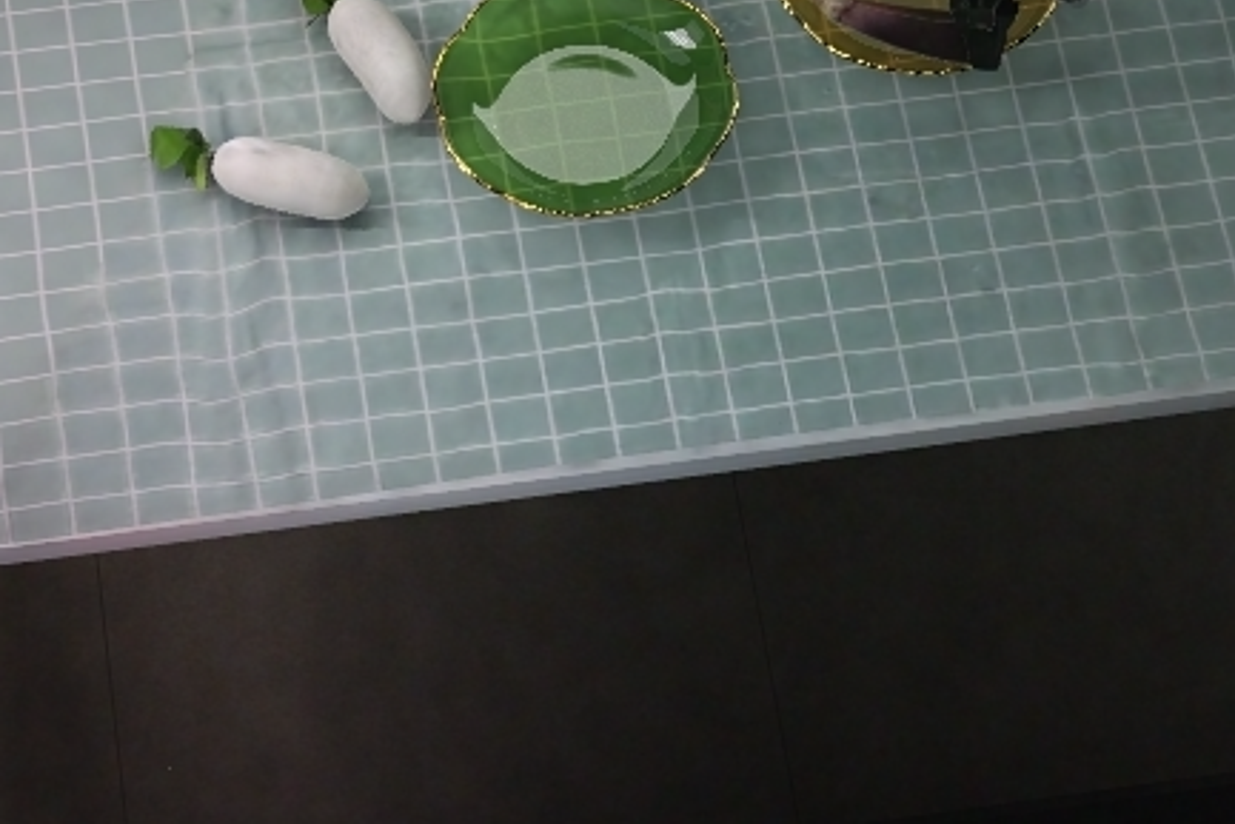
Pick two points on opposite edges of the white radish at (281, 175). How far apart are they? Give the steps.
Real size ≈ 18.7 cm
Opposite edges: (151, 143), (367, 197)
Size in the image = sqrt((367 - 151)^2 + (197 - 143)^2) = 223 px
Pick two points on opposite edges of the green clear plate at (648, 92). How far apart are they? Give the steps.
Real size ≈ 24.1 cm
Opposite edges: (439, 118), (729, 69)
Size in the image = sqrt((729 - 439)^2 + (118 - 69)^2) = 294 px
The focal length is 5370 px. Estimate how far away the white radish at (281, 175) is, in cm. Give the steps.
Depth = focal length * real size / size in the image = 5370 * 18.7 / 223 = 450.3 cm
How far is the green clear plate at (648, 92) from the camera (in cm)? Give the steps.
Depth = focal length * real size / size in the image = 5370 * 24.1 / 294 = 440.2 cm
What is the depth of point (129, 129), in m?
4.370
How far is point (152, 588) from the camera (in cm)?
498.5
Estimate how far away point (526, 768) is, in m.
4.899
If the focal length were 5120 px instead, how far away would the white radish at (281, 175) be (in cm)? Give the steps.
Depth = focal length * real size / size in the image = 5120 * 18.7 / 223 = 429.3 cm
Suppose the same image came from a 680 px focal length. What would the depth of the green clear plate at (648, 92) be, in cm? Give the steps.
Depth = focal length * real size / size in the image = 680 * 24.1 / 294 = 55.7 cm
